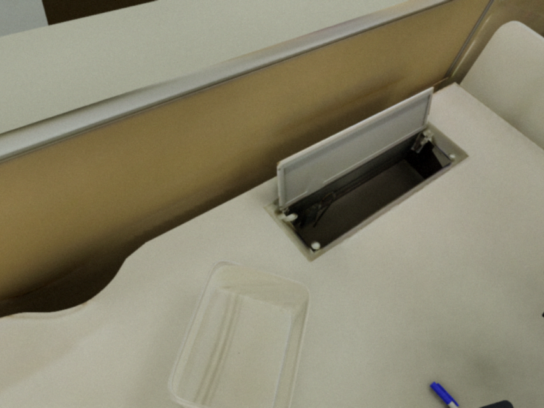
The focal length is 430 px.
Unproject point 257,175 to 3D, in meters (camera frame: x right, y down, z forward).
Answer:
(-0.031, -0.059, 0.896)

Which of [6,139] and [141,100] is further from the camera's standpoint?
[141,100]

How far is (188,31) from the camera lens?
1.088 meters

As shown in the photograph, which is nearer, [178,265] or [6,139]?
[6,139]

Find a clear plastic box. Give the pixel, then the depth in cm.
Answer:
(261, 327), 66.9 cm

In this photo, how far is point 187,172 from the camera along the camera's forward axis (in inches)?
28.39

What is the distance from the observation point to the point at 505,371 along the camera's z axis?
70.2 centimetres

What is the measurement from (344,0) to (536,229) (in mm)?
856

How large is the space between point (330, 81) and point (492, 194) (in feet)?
1.450

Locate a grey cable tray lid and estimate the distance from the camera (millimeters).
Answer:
[414,116], 962 millimeters

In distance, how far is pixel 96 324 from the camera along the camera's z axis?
0.630m

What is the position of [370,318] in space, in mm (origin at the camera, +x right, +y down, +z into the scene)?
(162, 190, 714)

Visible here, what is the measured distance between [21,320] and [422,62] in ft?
3.165

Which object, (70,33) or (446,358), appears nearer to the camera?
(446,358)

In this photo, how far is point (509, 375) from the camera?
700 millimetres

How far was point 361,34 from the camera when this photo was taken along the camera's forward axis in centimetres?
75.7

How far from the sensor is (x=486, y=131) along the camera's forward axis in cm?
106.0

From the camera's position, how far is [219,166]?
0.773m

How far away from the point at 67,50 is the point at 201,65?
0.991 ft
